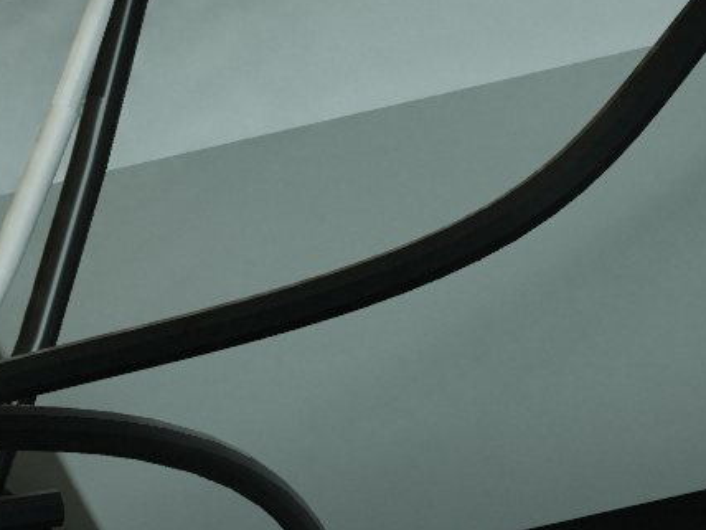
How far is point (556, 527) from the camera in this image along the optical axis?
3.223 feet

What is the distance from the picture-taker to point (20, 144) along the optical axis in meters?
0.642

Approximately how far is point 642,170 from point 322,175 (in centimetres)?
8.5

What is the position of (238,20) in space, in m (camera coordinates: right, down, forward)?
(-0.025, -0.054, 0.640)

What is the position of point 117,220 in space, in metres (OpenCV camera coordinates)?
(-0.054, -0.010, 0.669)

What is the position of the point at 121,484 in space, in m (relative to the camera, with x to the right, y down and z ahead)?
(-0.066, 0.063, 0.836)

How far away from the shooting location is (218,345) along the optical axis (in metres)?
0.384

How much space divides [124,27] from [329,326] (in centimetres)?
28.2

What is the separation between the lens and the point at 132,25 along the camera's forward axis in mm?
483

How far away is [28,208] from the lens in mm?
472

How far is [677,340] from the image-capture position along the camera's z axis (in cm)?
82.3

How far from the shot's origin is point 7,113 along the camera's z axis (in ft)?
2.104

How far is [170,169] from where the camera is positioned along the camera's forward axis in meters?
0.650

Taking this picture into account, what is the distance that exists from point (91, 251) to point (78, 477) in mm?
155

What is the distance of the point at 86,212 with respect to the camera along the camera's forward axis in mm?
474
